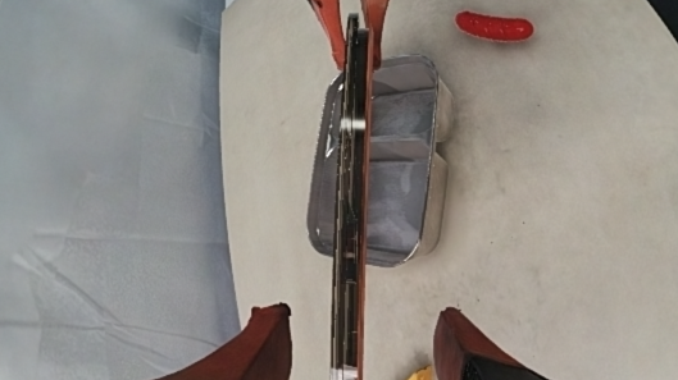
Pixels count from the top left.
**From the tips of the fingers, how far is it to the dark clear lid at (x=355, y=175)?
A: 0.035m
B: 0.066m
C: 0.019m**
B

**Determine the axial distance between the fingertips and the red sausage.
A: 0.276m
B: 0.447m**
A

**Need the left-right offset of point (x=473, y=232) wrt the fingertips.
A: right 0.106m
B: left 0.106m**
A

**depth of point (x=527, y=156)
A: 0.166m
B: 0.327m
C: 0.084m
D: 0.043m**
B

**left/right distance from the fingertips to point (x=376, y=12)
Report lengths in metres.**
right 0.005m

**what in-plane offset gets the end effector aligned with the red sausage in the wrist cam view
A: left 0.133m, down 0.159m
B: left 0.133m, up 0.159m
C: right 0.133m, down 0.159m
D: right 0.133m, up 0.159m**
D

